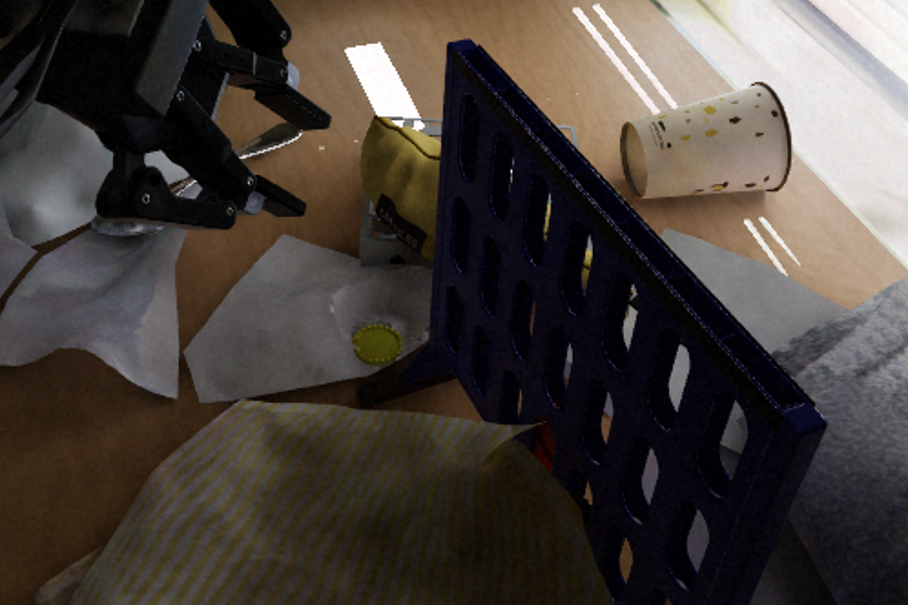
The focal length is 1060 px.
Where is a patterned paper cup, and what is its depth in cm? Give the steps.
Location: (660, 152)
Edge pixels: (620, 145), (791, 135)
Size in pixels = sqrt((791 - 620)^2 + (145 - 135)^2) = 171 px
Actual size: about 12.9 cm
Distance = focal length * actual size / size in pixels = 1060 * 12.9 / 171 = 80.0 cm
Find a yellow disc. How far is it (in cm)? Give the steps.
Location: (376, 347)
Edge pixels: (355, 345), (402, 345)
Size in pixels = 402 - 355 = 47 px
Actual size: about 3.0 cm
Distance = focal length * actual size / size in pixels = 1060 * 3.0 / 47 = 67.7 cm
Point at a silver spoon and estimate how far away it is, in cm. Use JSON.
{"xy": [261, 144], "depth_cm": 81.2}
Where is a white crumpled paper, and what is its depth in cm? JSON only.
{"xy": [81, 303], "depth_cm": 65.8}
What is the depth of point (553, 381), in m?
0.519
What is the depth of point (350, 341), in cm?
66.8
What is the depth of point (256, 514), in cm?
53.9
